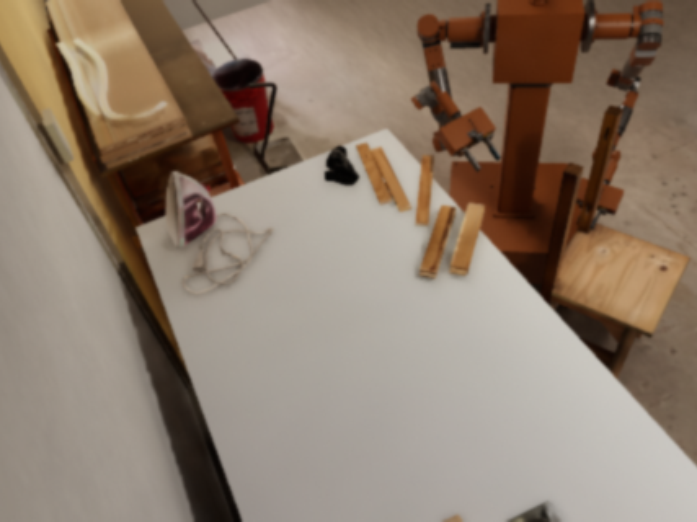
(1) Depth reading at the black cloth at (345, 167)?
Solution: about 2.09 m
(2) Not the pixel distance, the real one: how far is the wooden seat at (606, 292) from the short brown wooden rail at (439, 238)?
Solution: about 0.72 m
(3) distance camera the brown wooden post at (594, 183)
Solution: about 2.17 m
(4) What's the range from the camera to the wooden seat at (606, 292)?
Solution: about 2.16 m
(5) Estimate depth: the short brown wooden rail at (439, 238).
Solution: about 1.83 m
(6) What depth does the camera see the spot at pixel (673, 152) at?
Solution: about 3.24 m
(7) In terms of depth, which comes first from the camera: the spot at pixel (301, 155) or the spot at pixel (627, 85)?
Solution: the spot at pixel (627, 85)
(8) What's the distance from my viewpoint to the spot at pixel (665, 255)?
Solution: about 2.24 m
